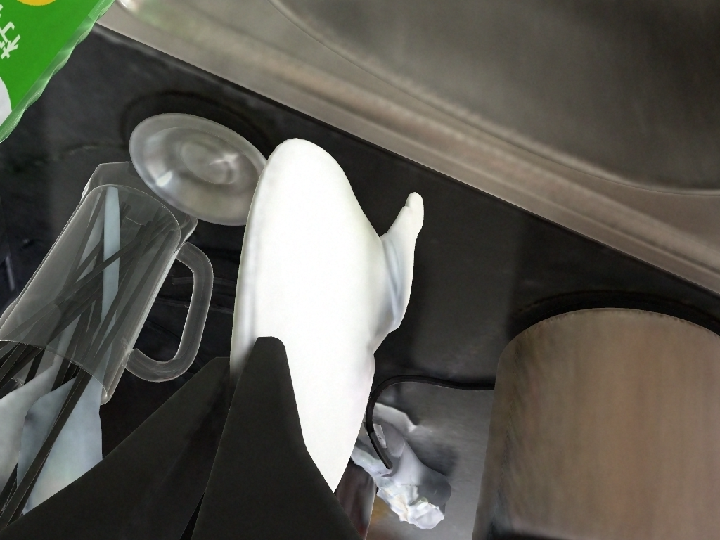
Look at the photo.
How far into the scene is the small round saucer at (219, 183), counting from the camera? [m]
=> ~0.426 m
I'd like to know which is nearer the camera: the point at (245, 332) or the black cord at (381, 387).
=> the point at (245, 332)
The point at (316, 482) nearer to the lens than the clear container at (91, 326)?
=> yes
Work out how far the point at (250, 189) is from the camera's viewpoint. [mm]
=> ~424 mm
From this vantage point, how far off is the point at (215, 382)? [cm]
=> ~9.1 cm
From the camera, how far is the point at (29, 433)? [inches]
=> ~14.8 in
